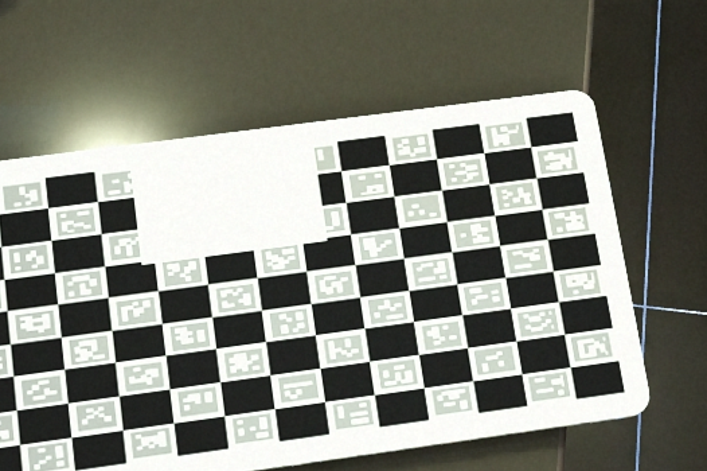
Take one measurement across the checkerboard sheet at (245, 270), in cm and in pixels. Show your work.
Actual size ~ 12.8 cm
Opposite edges: (226, 133), (274, 468)
Apparent size = sqrt((274 - 226)**2 + (468 - 133)**2) = 338 px
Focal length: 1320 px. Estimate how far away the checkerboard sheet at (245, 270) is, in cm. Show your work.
Depth = focal length * actual size / apparent size = 1320 * 12.8 / 338 = 50.0 cm
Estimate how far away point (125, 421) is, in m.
0.474
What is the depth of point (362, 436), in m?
0.478
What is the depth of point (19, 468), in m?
0.469
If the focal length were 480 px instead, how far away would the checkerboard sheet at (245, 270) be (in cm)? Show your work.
Depth = focal length * actual size / apparent size = 480 * 12.8 / 338 = 18.2 cm
